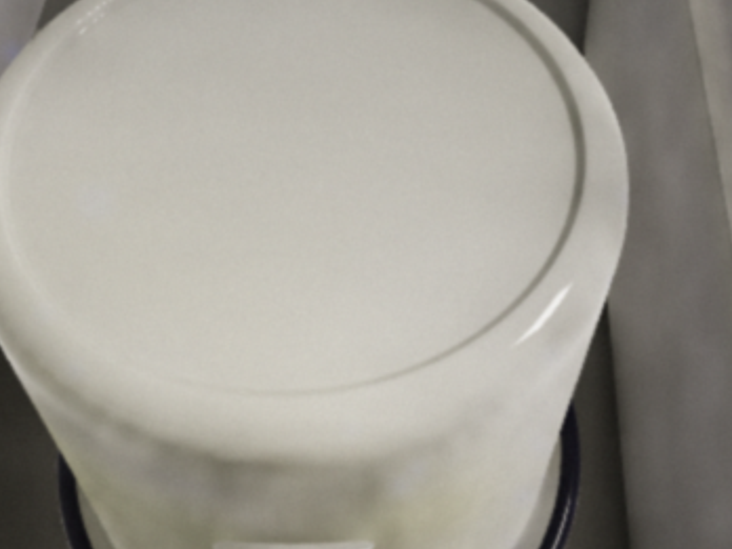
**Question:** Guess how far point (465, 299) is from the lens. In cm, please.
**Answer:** 11.2 centimetres.

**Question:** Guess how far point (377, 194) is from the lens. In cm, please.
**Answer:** 12.0 centimetres.

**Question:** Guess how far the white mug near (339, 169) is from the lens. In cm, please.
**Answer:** 12.2 centimetres.

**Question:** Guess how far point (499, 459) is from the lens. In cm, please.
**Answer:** 12.3 centimetres.

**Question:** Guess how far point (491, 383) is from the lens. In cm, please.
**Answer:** 10.7 centimetres.

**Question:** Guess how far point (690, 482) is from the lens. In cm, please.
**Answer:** 27.3 centimetres.

